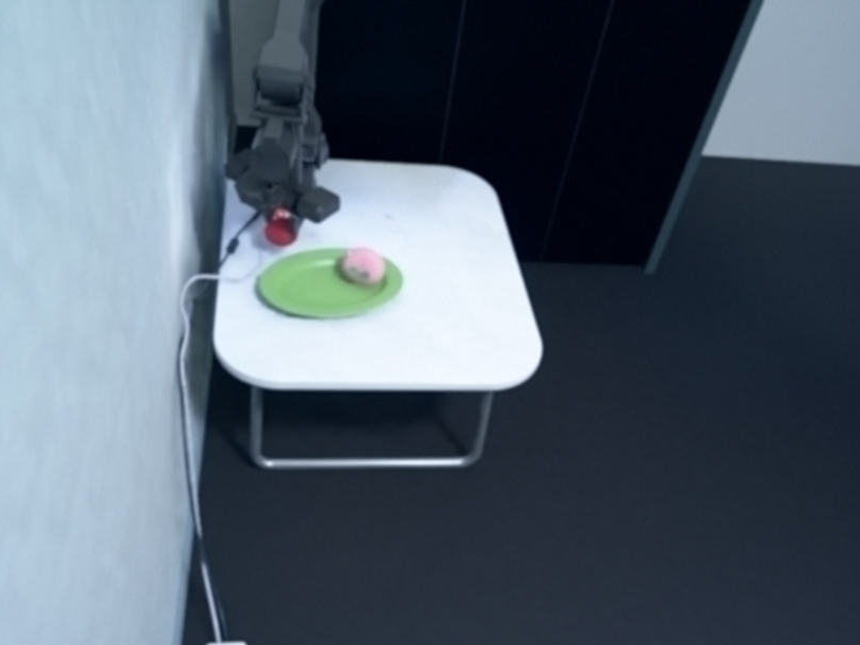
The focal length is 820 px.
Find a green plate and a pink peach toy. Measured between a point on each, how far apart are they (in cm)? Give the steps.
Green plate: pixel (304, 281), depth ≈ 130.4 cm
Pink peach toy: pixel (363, 269), depth ≈ 128.8 cm
Offset across the image ≈ 9.7 cm
Depth offset = 130.4 − 128.8 = 1.6 cm
Total distance = √(offset across the image² + depth offset²) = √(9.7² + 1.6²) = 9.8 cm
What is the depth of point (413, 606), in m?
1.314
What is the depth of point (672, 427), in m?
1.677
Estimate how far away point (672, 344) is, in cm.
186.3
